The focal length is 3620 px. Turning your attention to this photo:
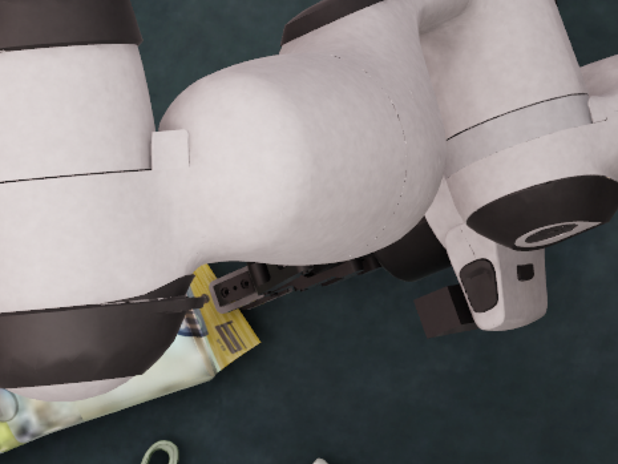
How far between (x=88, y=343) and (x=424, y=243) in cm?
48.3

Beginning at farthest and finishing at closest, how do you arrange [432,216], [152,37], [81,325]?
[152,37], [432,216], [81,325]

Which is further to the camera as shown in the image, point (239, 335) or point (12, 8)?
point (239, 335)

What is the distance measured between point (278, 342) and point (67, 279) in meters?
0.58

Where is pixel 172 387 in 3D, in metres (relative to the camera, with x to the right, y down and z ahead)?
(-0.087, 0.099, 2.310)

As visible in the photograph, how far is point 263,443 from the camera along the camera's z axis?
2.33 meters

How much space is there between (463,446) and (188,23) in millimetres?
329

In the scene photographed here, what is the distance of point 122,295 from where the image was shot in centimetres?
177.6

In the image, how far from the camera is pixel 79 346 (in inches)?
69.61

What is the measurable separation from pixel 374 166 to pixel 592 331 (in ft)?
1.73

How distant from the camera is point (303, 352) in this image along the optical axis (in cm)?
233.6

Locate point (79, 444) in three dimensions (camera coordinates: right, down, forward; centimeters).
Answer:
(-14.8, 13.7, 233.6)

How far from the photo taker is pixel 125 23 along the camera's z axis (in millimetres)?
1795

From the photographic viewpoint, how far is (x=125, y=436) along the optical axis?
2.33m

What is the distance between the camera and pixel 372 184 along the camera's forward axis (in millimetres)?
1834

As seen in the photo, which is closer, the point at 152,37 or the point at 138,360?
the point at 138,360

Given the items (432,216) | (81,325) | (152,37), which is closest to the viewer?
(81,325)

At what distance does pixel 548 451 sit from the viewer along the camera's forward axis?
2320mm

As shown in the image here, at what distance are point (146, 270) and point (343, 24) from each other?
0.22 metres

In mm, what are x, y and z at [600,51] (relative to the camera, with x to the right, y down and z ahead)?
(189, -117, 2353)

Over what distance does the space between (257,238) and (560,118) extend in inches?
13.08

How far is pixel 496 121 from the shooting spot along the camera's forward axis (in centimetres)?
207.1
